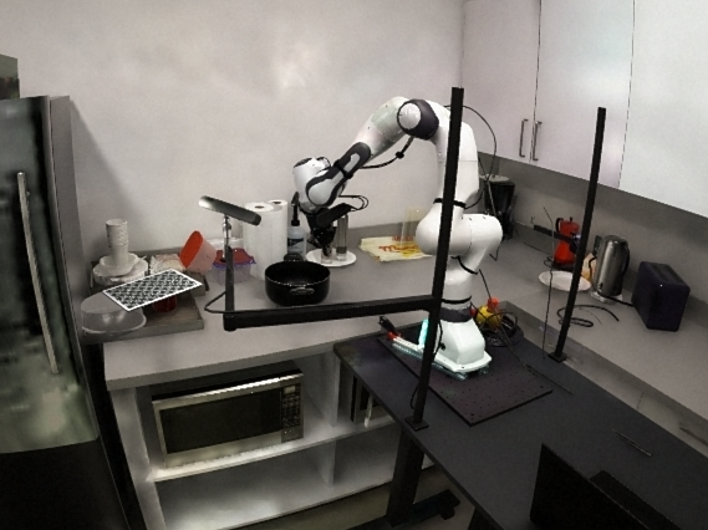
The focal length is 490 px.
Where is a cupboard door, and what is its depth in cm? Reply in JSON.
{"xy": [696, 70], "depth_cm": 123.6}
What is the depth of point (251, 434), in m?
1.600
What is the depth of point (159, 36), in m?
1.773
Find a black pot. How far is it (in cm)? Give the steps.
Position in the image: (301, 276)
Edges: (265, 279), (329, 279)
Span in pixels = 329 - 265 = 64 px
True span ≈ 23.1 cm
Distance = focal length * true span / span in pixels = 490 * 23.1 / 64 = 176.9 cm
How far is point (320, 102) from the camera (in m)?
2.133
